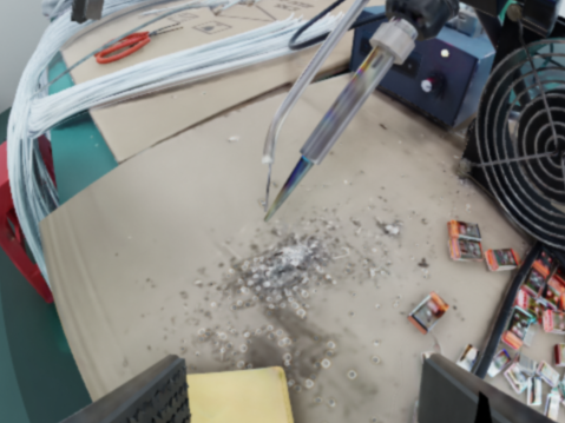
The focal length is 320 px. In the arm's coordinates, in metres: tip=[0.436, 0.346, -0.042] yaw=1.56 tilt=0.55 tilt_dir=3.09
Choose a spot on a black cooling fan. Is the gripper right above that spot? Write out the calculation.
Black cooling fan: pixel (556, 149)
Where the gripper would land: (302, 403)
Offset right in the image ≈ 0.130 m
Offset up in the image ≈ 0.094 m
Image right, in the arm's axes = (cos(yaw), sin(yaw)) = (cos(1.56), sin(1.56)) = (0.011, 1.000)
Image up, in the arm's axes = (-sin(yaw), cos(yaw)) = (-1.000, 0.011)
Move = offset right × image right + offset up × image up = 0.130 × (0.011, 1.000) + 0.094 × (-1.000, 0.011) = (-0.093, 0.131) m
Target = tip + move = (0.436, 0.346) + (-0.093, 0.131) = (0.343, 0.477) m
Length of the move = √((-0.093)² + 0.131²) = 0.161 m
Lined up (within 0.02 m)? 0.161 ≥ 0.02, so no
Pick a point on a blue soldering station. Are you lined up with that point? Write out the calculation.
Blue soldering station: pixel (421, 50)
Where the gripper would land: (302, 403)
Offset right in the image ≈ 0.089 m
Offset up in the image ≈ 0.215 m
Image right, in the arm's axes = (cos(yaw), sin(yaw)) = (cos(1.56), sin(1.56)) = (0.011, 1.000)
Image up, in the arm's axes = (-sin(yaw), cos(yaw)) = (-1.000, 0.011)
Move = offset right × image right + offset up × image up = 0.089 × (0.011, 1.000) + 0.215 × (-1.000, 0.011) = (-0.214, 0.091) m
Target = tip + move = (0.436, 0.346) + (-0.214, 0.091) = (0.222, 0.437) m
Length of the move = √((-0.214)² + 0.091²) = 0.233 m
Lined up (within 0.02 m)? 0.233 ≥ 0.02, so no
